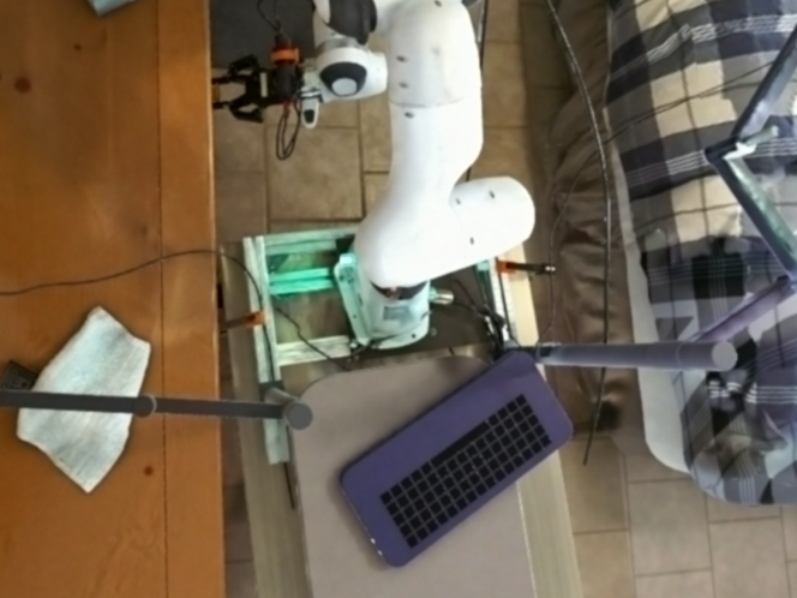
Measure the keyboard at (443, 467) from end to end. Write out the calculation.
True size ≈ 37.2 cm
Edges: (362, 524), (552, 392)
Size in the image = √((552 − 362)² + (524 − 392)²) = 231 px
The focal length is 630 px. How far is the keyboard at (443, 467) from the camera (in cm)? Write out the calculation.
Distance from the camera = focal length × true size / size in the image = 630 × 37.2 / 231 = 101.5 cm
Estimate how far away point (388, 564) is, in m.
0.971
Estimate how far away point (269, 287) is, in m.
1.149
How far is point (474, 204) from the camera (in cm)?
82.0
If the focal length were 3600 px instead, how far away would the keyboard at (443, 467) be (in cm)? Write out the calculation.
Distance from the camera = focal length × true size / size in the image = 3600 × 37.2 / 231 = 579.7 cm
